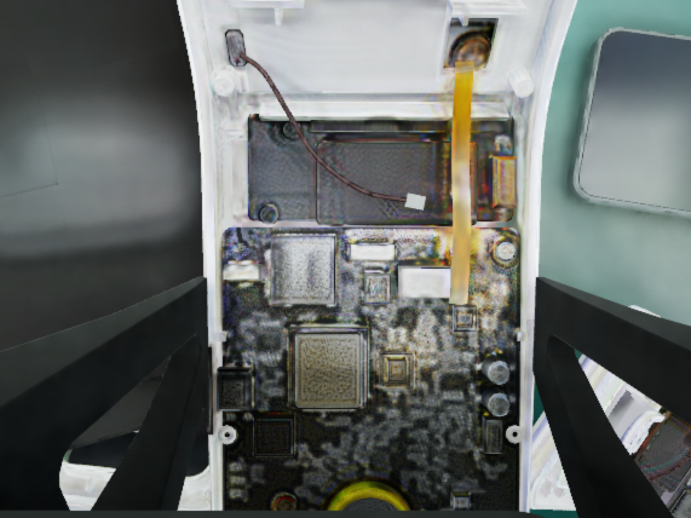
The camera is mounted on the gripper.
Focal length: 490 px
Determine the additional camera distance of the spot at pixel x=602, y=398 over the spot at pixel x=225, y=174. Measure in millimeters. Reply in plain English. From the viewpoint, the spot at pixel x=602, y=398 is farther than the spot at pixel x=225, y=174 by approximately 48 millimeters.
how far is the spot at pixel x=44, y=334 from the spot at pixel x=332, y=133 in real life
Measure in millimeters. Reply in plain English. The distance of the spot at pixel x=332, y=133 from the spot at pixel x=44, y=334 is about 102 millimeters.
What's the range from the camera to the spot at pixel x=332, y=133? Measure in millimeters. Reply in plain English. Relative to the camera, the spot at pixel x=332, y=133 sits at a depth of 113 millimeters.
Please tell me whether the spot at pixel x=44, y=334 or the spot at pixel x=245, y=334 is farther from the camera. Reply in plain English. From the camera's viewpoint, the farther of the spot at pixel x=44, y=334 and the spot at pixel x=245, y=334 is the spot at pixel x=44, y=334.
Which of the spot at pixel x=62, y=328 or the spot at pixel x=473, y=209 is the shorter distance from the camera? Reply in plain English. Comparing how far the spot at pixel x=62, y=328 and the spot at pixel x=473, y=209 are from the camera, the nearer is the spot at pixel x=473, y=209.
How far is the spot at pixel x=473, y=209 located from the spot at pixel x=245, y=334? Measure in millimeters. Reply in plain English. Measured in 3D, the distance from the spot at pixel x=473, y=209 to the spot at pixel x=245, y=334 is 59 millimeters.
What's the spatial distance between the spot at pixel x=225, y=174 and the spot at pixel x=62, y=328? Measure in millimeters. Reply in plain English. From the spot at pixel x=225, y=174 to the spot at pixel x=62, y=328 it is 72 millimeters.
